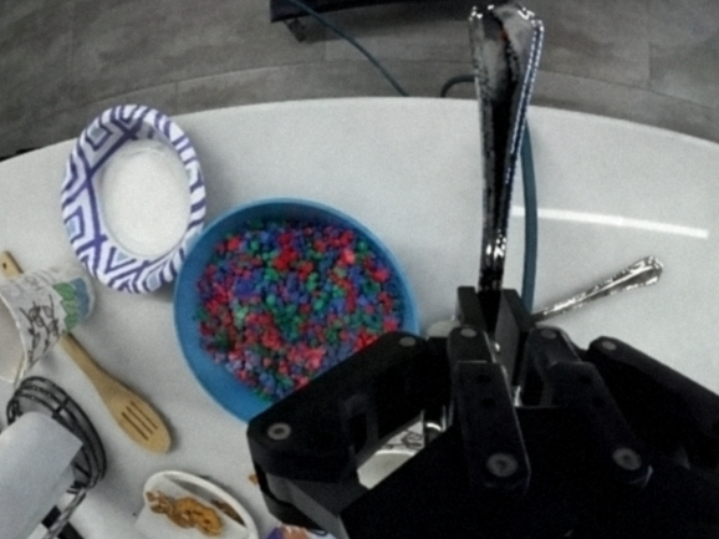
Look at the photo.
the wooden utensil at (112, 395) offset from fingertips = 34.2cm left, 16.8cm down, 14.3cm forward.
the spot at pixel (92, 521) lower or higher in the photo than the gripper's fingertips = Lower.
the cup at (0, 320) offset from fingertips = 40.4cm left, 4.8cm down, 8.5cm forward.
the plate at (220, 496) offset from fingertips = 23.1cm left, 28.1cm down, 12.1cm forward.
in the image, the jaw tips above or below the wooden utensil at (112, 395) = Above.
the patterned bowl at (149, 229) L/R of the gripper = Left.
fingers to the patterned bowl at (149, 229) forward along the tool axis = 16.3cm.
